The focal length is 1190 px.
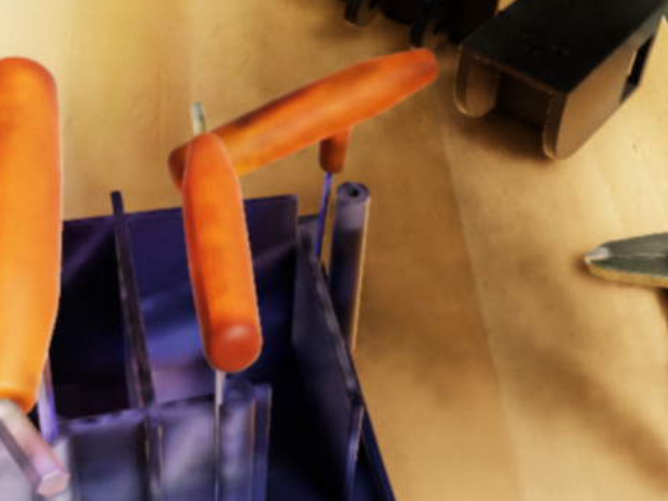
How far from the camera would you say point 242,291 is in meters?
0.234

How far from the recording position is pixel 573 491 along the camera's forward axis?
34.9 cm

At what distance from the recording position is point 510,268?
16.21 inches

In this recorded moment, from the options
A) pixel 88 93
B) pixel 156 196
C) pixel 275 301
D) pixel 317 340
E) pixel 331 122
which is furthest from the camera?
pixel 88 93

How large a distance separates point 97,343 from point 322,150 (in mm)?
90

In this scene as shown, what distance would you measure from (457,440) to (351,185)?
87 mm

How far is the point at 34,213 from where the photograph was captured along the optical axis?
0.646 ft

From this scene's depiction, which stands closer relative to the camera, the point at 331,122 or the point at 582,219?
the point at 331,122

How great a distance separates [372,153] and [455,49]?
79 mm

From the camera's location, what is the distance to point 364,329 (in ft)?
1.271

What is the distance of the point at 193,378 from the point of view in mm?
361

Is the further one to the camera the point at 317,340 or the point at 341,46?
the point at 341,46

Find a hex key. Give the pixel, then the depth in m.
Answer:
[370, 80], 0.300 m

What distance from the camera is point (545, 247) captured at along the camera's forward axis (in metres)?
0.420

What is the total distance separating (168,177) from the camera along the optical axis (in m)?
0.432

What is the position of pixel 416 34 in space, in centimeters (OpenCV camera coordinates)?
(3.3, -8.7, 47.6)

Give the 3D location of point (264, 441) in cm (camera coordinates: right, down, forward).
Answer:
(-1.7, 4.7, 29.3)

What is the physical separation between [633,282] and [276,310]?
13.3 cm
